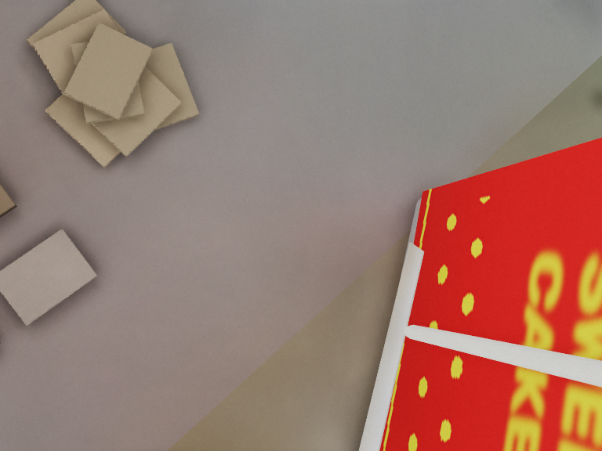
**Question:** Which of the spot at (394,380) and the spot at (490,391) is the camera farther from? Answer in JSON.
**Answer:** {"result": "spot at (394,380)"}

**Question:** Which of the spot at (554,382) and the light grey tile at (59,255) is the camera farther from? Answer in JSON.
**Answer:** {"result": "light grey tile at (59,255)"}

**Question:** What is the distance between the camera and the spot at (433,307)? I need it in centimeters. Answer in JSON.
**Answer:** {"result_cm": 41.8}

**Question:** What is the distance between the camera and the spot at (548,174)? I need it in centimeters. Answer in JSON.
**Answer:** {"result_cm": 33.6}

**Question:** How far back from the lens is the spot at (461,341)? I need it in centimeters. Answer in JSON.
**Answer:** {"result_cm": 36.6}

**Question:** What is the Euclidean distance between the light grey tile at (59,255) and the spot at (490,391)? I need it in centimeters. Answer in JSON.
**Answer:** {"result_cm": 26.8}

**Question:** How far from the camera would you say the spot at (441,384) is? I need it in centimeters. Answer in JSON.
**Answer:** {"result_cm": 38.2}

